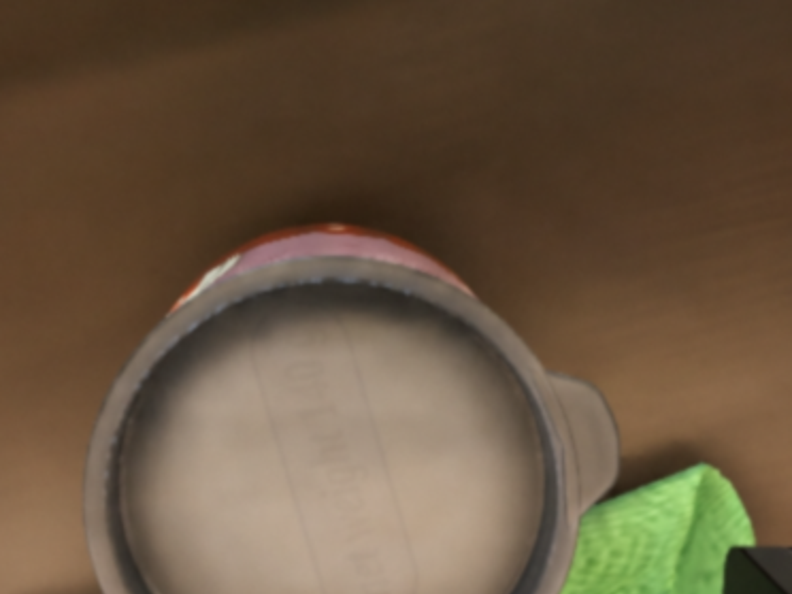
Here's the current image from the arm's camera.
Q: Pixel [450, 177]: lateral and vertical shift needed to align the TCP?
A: 0.8 in right and 1.9 in up should do it.
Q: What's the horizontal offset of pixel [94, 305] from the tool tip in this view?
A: 1.7 in left.
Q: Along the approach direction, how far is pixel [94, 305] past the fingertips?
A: About 2.6 in, forward only.
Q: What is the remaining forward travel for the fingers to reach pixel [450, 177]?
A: About 2.6 in along the axis.
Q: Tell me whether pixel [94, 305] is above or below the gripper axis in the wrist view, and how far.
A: Should be 1.0 in up.
